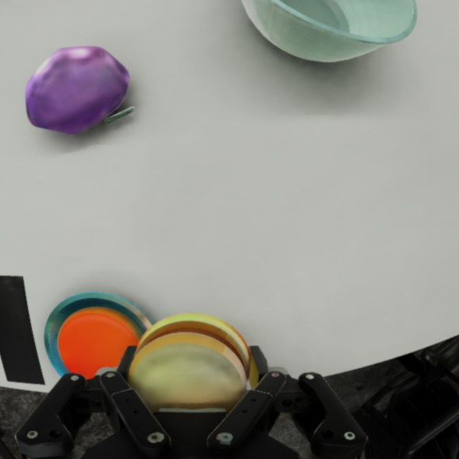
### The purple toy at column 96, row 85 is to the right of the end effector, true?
no

